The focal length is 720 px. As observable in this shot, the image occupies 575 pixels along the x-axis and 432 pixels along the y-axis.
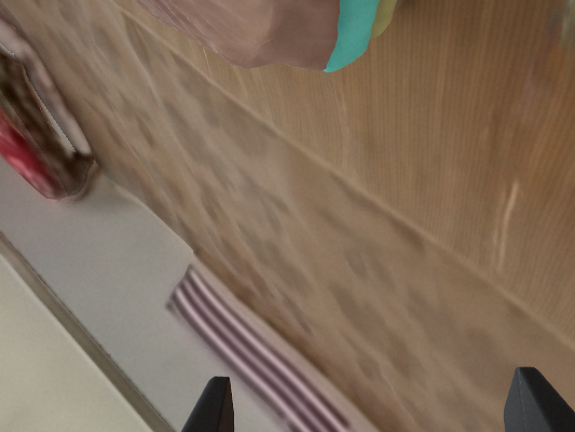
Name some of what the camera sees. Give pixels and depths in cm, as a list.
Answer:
- red cloth (35,170): 167.7 cm

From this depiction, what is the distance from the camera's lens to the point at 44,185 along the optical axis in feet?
5.61

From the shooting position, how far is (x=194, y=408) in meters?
0.11

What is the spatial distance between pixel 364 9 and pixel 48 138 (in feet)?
4.64

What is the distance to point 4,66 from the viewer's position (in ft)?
4.76

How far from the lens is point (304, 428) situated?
146.5cm

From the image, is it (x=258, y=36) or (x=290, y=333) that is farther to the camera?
(x=290, y=333)

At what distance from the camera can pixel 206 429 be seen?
0.353ft

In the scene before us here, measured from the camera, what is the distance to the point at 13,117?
5.102 feet

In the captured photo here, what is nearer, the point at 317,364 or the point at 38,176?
the point at 317,364

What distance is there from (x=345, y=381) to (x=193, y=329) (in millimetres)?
399

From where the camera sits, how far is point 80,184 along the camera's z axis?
1788mm

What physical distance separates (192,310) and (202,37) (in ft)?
4.23

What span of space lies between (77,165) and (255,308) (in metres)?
0.59

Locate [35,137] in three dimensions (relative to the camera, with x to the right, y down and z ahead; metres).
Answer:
(-0.560, -0.174, 1.612)

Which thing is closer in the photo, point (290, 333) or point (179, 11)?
point (179, 11)

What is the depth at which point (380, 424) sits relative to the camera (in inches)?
53.95

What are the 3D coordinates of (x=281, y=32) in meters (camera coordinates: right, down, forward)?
(-0.003, -0.085, 0.333)
